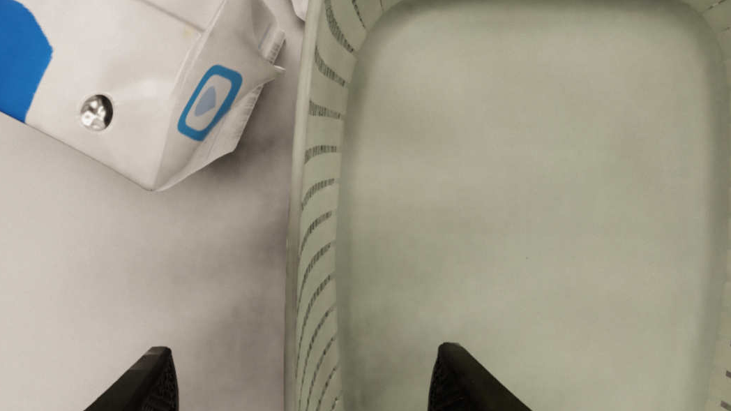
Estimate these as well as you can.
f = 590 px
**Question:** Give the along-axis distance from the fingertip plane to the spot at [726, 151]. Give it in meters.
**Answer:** 0.081 meters

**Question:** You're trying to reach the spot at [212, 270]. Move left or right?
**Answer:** left

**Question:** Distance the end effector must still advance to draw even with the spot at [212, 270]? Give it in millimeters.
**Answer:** 84 millimeters

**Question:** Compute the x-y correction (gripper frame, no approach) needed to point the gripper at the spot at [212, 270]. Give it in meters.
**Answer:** left 0.032 meters; down 0.014 meters

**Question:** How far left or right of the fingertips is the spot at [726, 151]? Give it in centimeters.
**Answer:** right 13.9 centimeters

